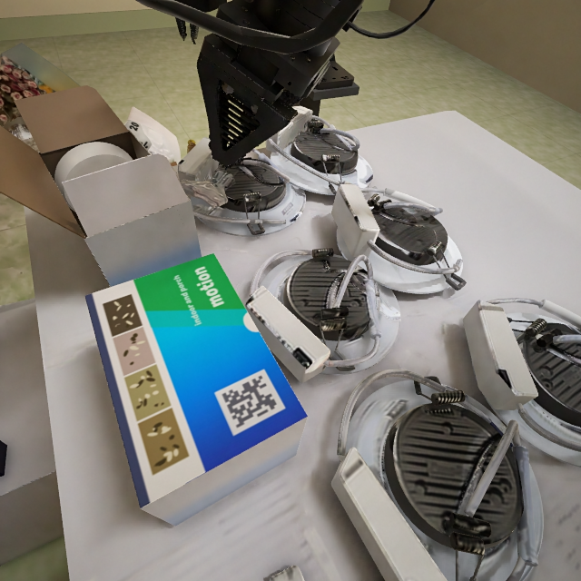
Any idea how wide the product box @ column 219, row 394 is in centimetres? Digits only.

7.8

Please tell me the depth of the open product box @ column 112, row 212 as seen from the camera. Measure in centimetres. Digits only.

22.8

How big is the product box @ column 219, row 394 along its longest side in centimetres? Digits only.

13.2

